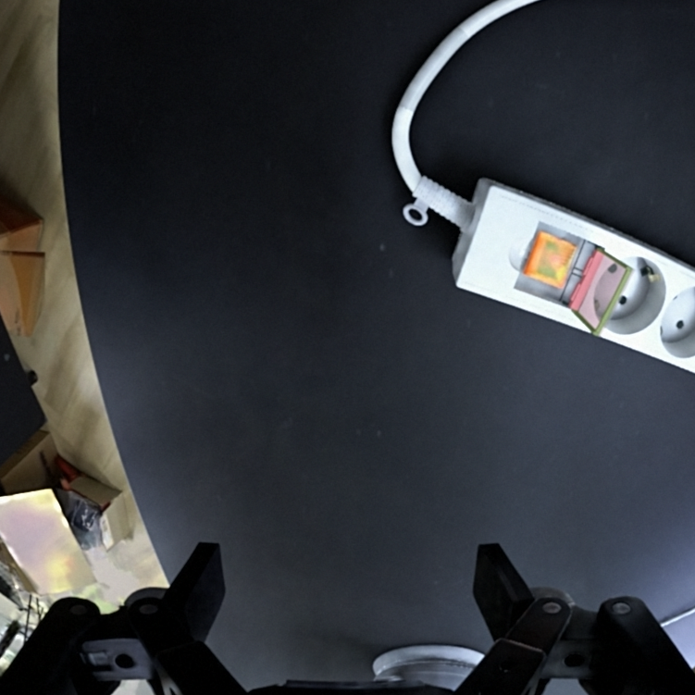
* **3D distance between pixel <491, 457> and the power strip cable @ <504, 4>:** 26.5 centimeters
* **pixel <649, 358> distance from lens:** 23.9 centimeters
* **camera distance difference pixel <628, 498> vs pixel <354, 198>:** 5.8 centimeters
